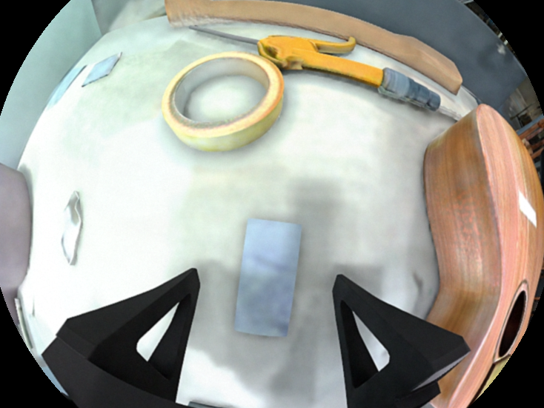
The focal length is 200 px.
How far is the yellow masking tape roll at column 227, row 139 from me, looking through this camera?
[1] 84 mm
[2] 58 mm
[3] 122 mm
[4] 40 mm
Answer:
3
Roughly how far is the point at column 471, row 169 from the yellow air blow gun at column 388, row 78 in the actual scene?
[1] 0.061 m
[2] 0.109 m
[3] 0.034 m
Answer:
2
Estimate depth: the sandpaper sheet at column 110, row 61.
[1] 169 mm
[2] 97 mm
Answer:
1
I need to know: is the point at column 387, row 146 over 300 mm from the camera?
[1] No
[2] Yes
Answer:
1
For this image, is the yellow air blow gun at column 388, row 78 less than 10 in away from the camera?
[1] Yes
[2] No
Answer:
1
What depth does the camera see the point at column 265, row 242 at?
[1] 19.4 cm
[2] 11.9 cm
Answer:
2
